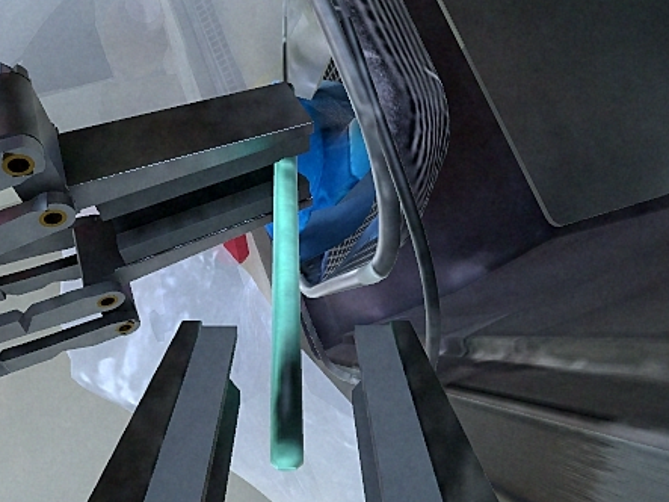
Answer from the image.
Along the camera's viewing axis, the mint green handled utensil at x=293, y=458 is 10.6 cm out.
From the lens, pixel x=435, y=138 is about 16.9 cm away.
Of the two, pixel x=588, y=495 and pixel x=598, y=262, the farther is pixel x=598, y=262.
The depth at pixel x=89, y=189 is 11.7 cm.
Pixel x=89, y=189 and the mint green handled utensil at x=293, y=458 sit about 7.7 cm from each other.
Seen from the camera, pixel x=462, y=260 lies at a depth of 37.8 cm.
